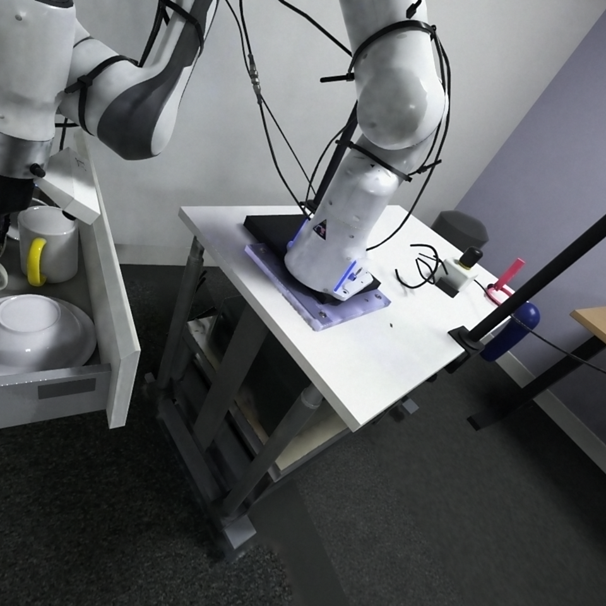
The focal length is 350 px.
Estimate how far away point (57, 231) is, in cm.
53.7
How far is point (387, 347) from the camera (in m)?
0.708
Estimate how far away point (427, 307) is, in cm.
89.4
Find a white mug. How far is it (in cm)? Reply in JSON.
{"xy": [57, 264], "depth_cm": 56.3}
